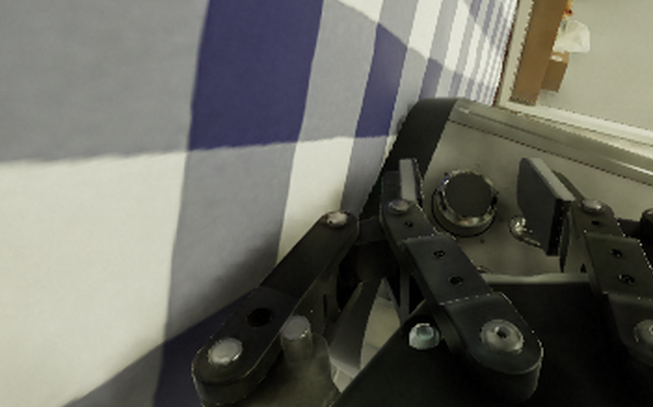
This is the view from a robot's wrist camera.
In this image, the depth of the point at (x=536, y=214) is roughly 135 mm.
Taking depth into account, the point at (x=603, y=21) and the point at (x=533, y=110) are 683 mm apart.
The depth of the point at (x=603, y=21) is 1337 mm.
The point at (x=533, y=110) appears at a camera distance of 1083 mm.
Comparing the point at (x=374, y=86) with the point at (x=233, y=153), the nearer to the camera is the point at (x=233, y=153).
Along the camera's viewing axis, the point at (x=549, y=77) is 1036 mm out.
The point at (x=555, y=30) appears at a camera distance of 883 mm.
